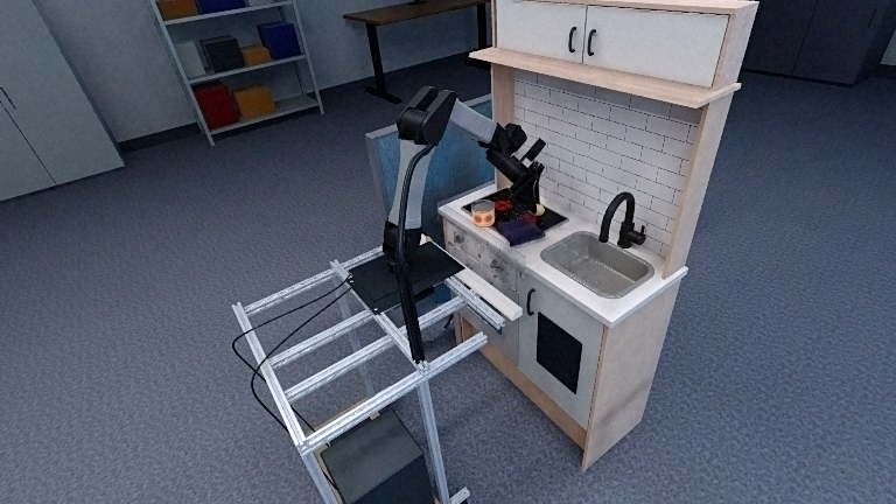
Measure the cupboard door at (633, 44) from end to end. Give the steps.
Actual size ≈ 26.8 cm
Edge pixels: (584, 40), (720, 51)
Size in the image = √((720 - 584)² + (51 - 40)²) = 136 px
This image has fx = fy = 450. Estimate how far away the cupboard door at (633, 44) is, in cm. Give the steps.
Distance = focal length × actual size / size in the image = 450 × 26.8 / 136 = 88.7 cm
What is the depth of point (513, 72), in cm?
125.2
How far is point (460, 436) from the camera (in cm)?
142.8
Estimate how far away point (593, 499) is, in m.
1.239
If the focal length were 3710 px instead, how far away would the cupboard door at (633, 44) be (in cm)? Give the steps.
Distance = focal length × actual size / size in the image = 3710 × 26.8 / 136 = 731.1 cm
